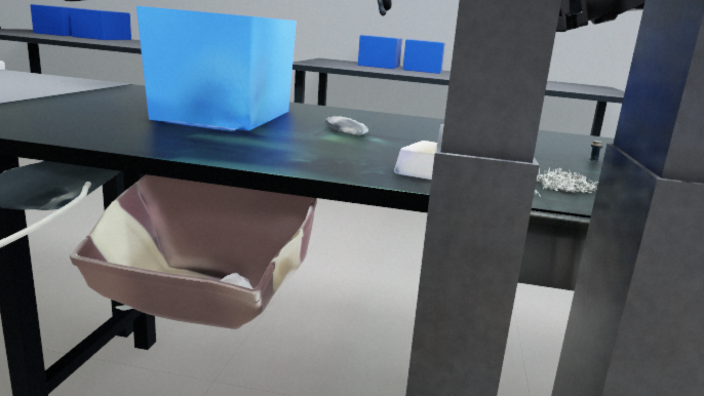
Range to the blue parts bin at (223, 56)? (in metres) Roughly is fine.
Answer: 0.82 m
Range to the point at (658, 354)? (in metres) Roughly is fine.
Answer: 0.23 m
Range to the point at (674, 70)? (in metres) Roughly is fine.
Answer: 0.20 m
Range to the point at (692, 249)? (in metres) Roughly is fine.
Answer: 0.21 m
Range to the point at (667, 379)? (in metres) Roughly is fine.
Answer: 0.23 m
